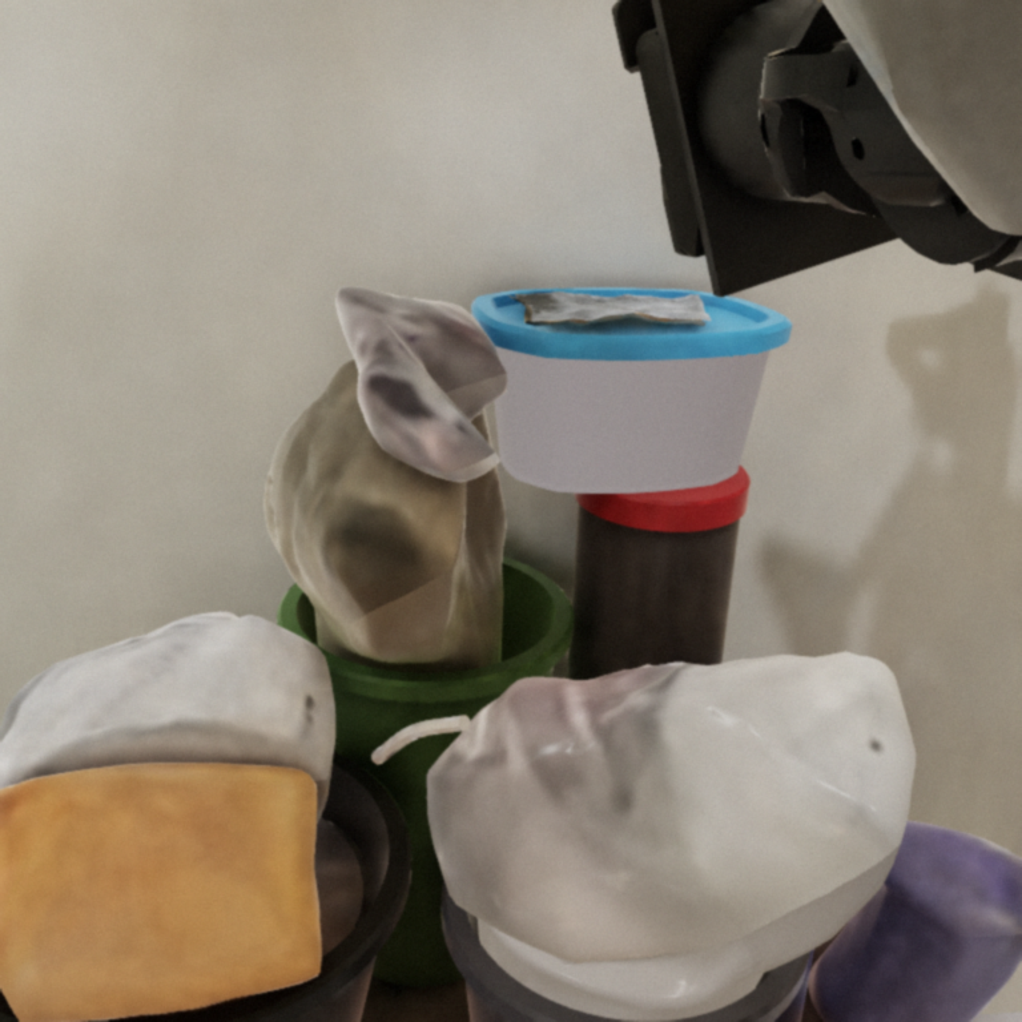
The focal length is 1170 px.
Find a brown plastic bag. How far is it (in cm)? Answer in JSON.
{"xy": [398, 528], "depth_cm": 47.0}
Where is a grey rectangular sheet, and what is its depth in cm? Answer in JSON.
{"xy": [679, 310], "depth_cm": 60.1}
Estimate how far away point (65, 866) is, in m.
0.441
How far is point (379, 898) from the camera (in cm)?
49.2
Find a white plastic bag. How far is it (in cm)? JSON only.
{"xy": [703, 840], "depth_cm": 43.7}
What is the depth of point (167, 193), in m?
0.619
